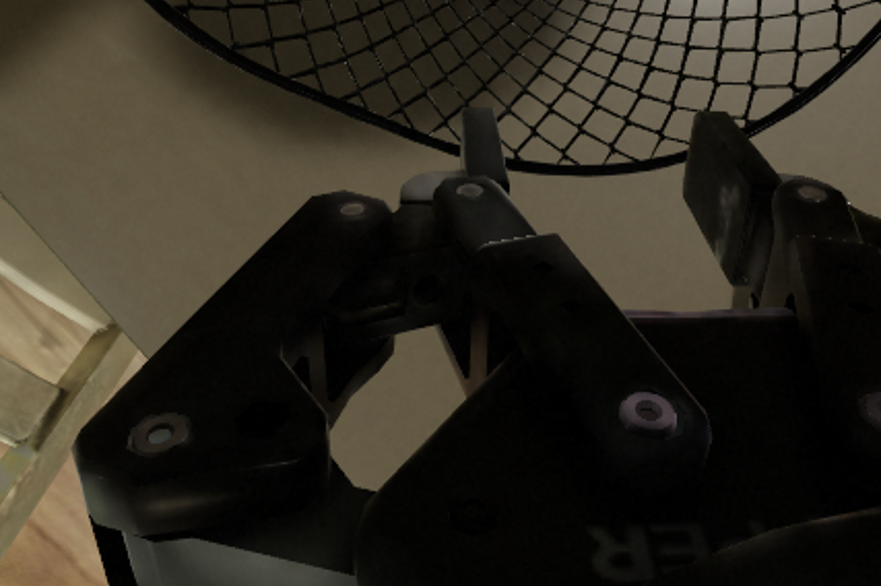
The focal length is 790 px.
How far in the gripper's pointing direction does the black mesh basket @ <254, 69> lie beyond the fingertips? No need to be exact.

2 centimeters

Approach-axis distance from fingertips to pixel <29, 161>, please.
Options: 9 centimeters | 13 centimeters | 26 centimeters | 18 centimeters

13 centimeters

Could you work out how far sideways the hand needs to shift to line up with the black mesh basket @ <254, 69>?
Options: left: 8 centimeters | right: 8 centimeters

left: 8 centimeters

How far do the fingertips need to slide left or right to match up with pixel <681, 289>?
Options: left: 7 centimeters | right: 7 centimeters

right: 7 centimeters

You're trying to reach pixel <29, 161>. Move left or right?
Options: right | left

left

